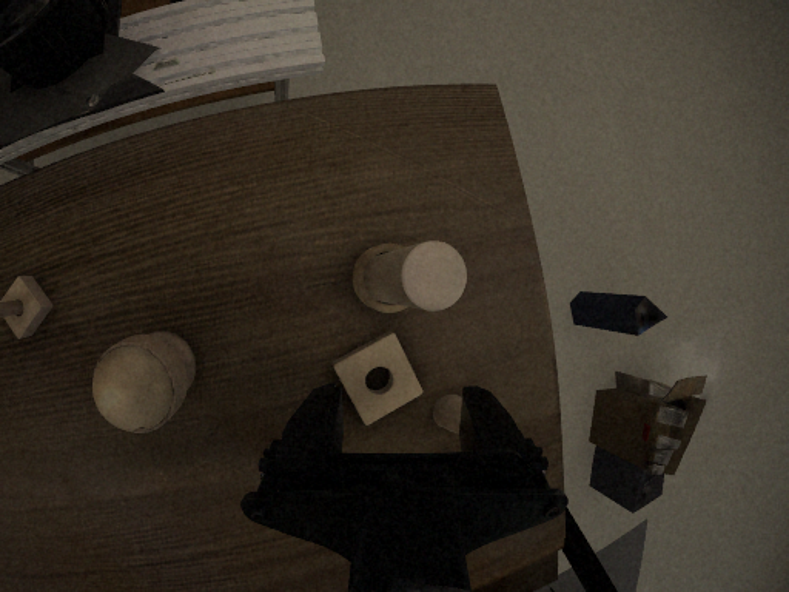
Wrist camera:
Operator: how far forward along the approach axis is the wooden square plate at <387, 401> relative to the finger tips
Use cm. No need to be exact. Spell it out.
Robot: Seven centimetres.
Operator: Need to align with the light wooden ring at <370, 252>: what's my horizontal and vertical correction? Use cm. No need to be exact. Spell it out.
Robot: Two centimetres left, then six centimetres up.
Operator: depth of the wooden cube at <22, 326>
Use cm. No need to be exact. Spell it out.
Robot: Eighteen centimetres.
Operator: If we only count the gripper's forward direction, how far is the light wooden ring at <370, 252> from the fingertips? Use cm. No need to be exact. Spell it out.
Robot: Eight centimetres.
